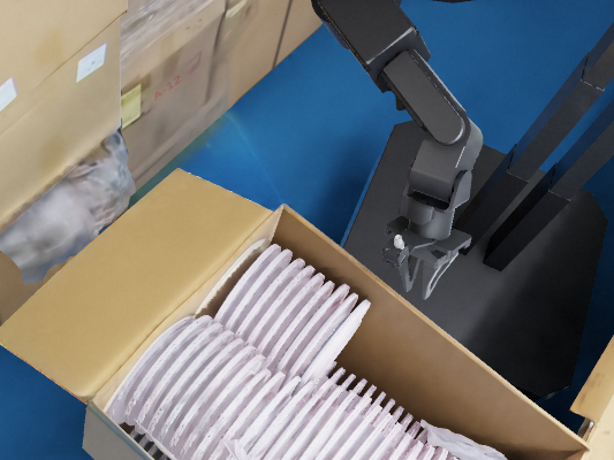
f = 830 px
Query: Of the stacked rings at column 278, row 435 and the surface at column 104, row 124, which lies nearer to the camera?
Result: stacked rings at column 278, row 435
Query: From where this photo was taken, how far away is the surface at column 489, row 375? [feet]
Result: 4.0
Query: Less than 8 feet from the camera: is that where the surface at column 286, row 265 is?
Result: yes
